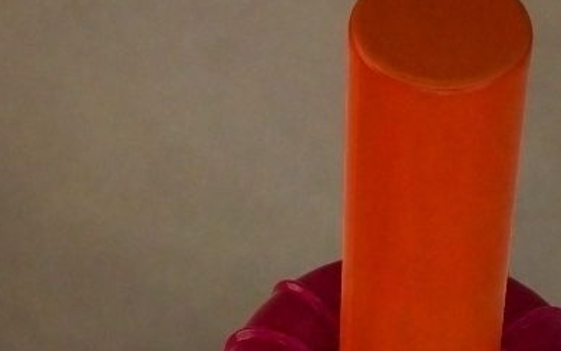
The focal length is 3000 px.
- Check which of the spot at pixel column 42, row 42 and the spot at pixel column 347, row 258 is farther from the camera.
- the spot at pixel column 42, row 42
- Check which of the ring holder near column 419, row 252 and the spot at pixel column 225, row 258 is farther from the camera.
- the spot at pixel column 225, row 258
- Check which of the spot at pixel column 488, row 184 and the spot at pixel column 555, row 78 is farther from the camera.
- the spot at pixel column 555, row 78
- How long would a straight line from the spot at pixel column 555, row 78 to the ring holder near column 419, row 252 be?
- 25.5 centimeters
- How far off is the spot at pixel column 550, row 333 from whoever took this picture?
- 72.6 centimeters
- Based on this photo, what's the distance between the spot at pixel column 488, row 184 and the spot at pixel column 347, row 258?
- 4.7 centimeters
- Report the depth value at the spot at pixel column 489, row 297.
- 67.8 centimeters
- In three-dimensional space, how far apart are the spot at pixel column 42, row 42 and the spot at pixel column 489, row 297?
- 27.1 centimeters
